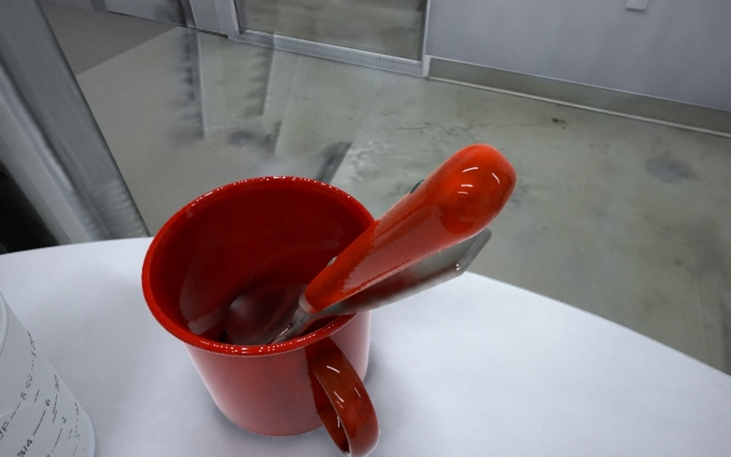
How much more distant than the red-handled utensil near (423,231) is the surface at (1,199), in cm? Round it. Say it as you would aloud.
fifty-nine centimetres

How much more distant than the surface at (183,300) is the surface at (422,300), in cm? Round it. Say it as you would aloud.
six centimetres

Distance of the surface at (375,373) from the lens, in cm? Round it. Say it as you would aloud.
twenty-one centimetres

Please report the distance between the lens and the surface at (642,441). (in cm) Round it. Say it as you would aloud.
nineteen centimetres

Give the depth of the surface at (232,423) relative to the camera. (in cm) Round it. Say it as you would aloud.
twenty centimetres

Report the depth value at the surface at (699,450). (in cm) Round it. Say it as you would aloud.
nineteen centimetres

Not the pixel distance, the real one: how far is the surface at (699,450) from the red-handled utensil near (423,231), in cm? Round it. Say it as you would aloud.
twenty centimetres

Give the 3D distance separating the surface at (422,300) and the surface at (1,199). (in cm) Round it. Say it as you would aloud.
seventy-two centimetres

